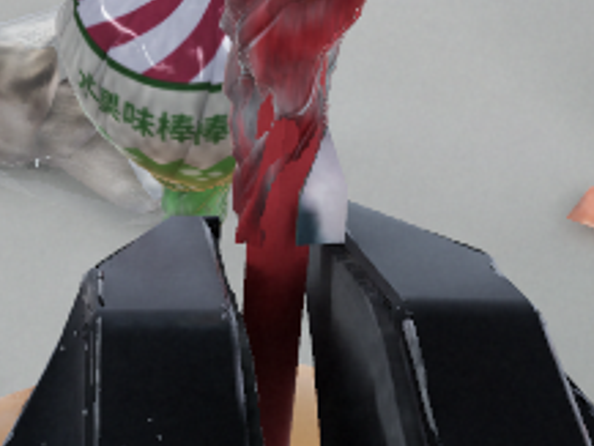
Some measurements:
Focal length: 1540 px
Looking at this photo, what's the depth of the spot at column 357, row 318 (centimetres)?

It's about 8.3 cm away.

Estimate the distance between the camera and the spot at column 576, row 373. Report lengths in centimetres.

About 52.4 cm from the camera.

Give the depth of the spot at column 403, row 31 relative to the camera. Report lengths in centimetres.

Depth: 68.4 cm.

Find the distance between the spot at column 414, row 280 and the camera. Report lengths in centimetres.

Somewhere near 8.1 cm.

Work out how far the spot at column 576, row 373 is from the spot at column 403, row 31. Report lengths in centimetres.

Straight line: 21.3 cm.

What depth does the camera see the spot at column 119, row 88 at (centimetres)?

Its depth is about 14.3 cm.

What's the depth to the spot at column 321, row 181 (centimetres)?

The spot at column 321, row 181 sits about 8.9 cm away.

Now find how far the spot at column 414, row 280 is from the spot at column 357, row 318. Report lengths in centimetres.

Just about 0.4 cm.

